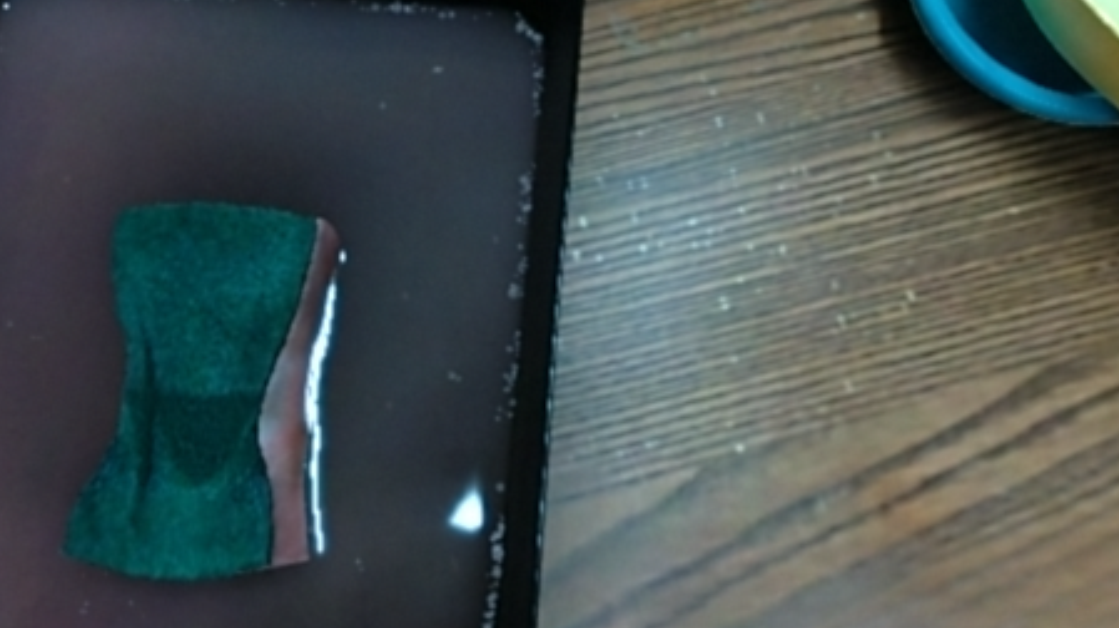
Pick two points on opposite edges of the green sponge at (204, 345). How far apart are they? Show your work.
Physical size ≈ 9.3 cm
Edge pixels: (182, 580), (218, 204)
Size in the image = sqrt((218 - 182)^2 + (580 - 204)^2) = 378 px
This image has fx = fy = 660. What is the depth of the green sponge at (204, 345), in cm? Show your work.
Depth = focal length * physical size / size in the image = 660 * 9.3 / 378 = 16.2 cm
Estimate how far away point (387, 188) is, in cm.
19.3
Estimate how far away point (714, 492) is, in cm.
18.5
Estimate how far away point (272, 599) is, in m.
0.173
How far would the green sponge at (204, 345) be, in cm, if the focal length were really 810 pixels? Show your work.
Depth = focal length * physical size / size in the image = 810 * 9.3 / 378 = 19.9 cm
